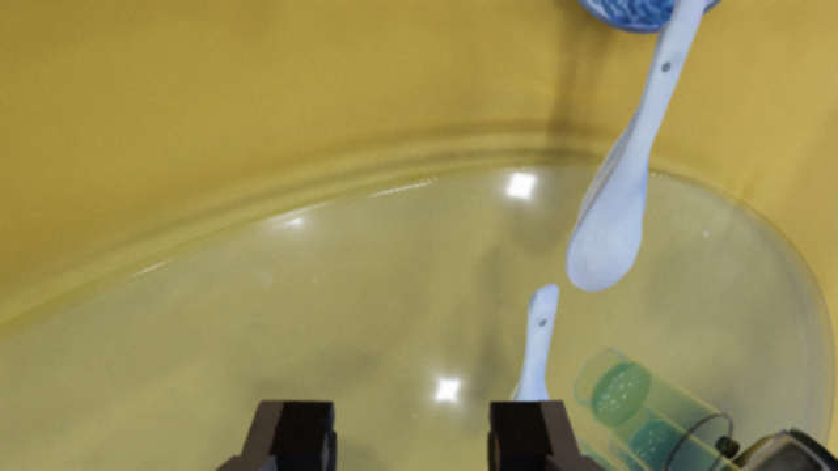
side shift to align with the green drinking glass located at 626,407 (cm): right by 11.1
tool tip to the white spoon located at 604,233 (cm): 19.9
jaw tip to point 520,382 distance (cm): 19.3
Up or down in image to aim the gripper at point 660,12: up
point 660,12 lateral side vs the fingertips: right
point 629,189 left or right of hand: right
TCP to the green drinking glass located at 626,407 along tool axis (cm): 16.1
